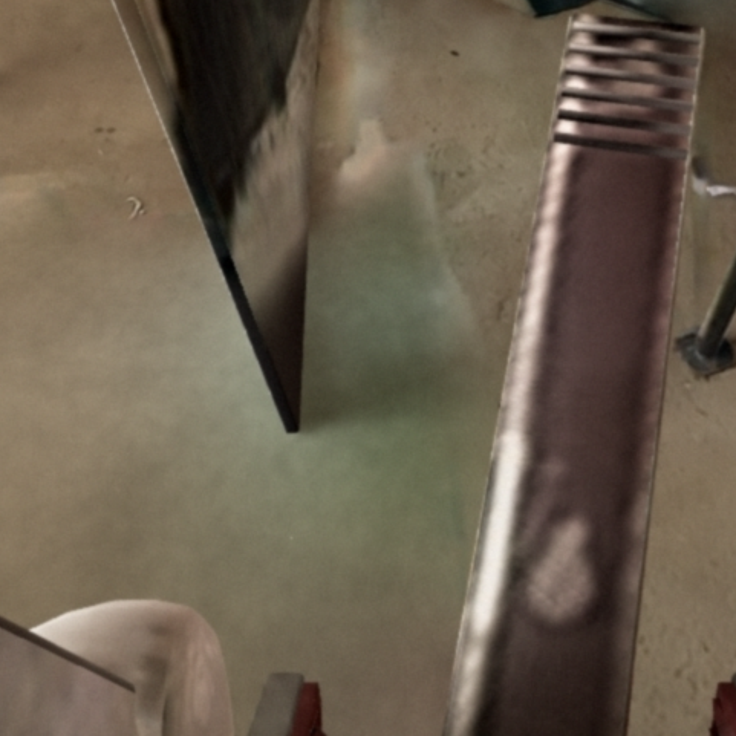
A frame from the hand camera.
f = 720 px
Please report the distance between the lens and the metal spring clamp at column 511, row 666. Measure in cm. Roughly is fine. about 10 cm
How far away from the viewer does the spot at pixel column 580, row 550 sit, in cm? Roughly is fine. about 10 cm
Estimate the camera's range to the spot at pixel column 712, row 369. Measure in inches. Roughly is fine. about 41 in
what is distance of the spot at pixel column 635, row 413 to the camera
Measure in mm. about 106 mm
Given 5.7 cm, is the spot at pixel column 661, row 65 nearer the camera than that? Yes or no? no
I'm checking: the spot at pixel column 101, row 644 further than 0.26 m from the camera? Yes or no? no
